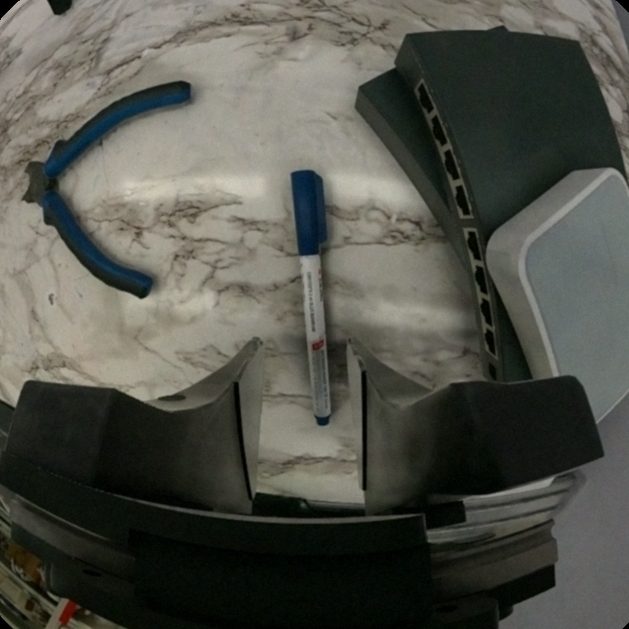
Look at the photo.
Tell me the distance between the dark grey network switch at <380, 105> and the marker at <314, 282>.
[a] 0.187 metres
[b] 0.042 metres
[c] 0.089 metres
[d] 0.020 metres
Answer: [c] 0.089 metres
Tell me the distance between the small network switch at <591, 265> and the pliers at <179, 88>.
[a] 0.201 metres
[b] 0.375 metres
Answer: [a] 0.201 metres
Tell me the distance between point <367, 453> and point <306, 211>.
[a] 0.229 metres
[b] 0.106 metres
[c] 0.491 metres
[d] 1.056 metres
Answer: [b] 0.106 metres
Tell me the distance between point <384, 222> and point <535, 95>.
[a] 0.192 metres
[b] 0.050 metres
[c] 0.375 metres
[d] 0.098 metres
Answer: [d] 0.098 metres
Tell me the distance between point <546, 312> and point <384, 110>.
[a] 0.101 metres
[b] 0.151 metres
Answer: [a] 0.101 metres
Ranking the small network switch at <591, 265> and the dark grey network switch at <380, 105> by distance from the camera, which comes out farther?
[a] the small network switch
[b] the dark grey network switch
Answer: [b] the dark grey network switch
